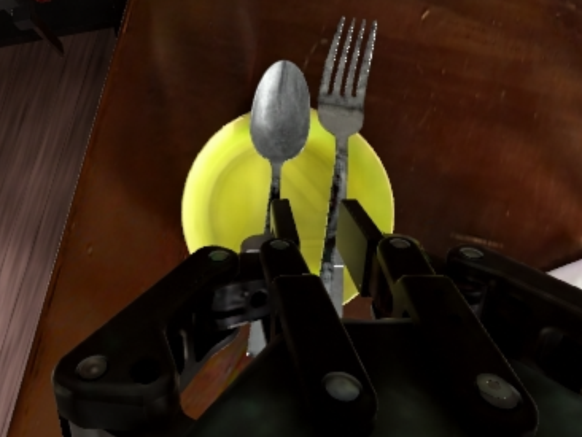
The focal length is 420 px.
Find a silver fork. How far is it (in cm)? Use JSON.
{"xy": [347, 118], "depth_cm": 23.8}
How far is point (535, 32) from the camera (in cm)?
30.0
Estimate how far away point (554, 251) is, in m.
0.287
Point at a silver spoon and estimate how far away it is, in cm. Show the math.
Pixel: (283, 131)
Endpoints: (254, 146), (303, 146)
Apparent size = 303 − 254 = 49 px
Actual size ≈ 2.7 cm
Distance = focal length × actual size ÷ apparent size = 420 × 2.7 ÷ 49 = 23.1 cm
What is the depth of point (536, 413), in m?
0.066
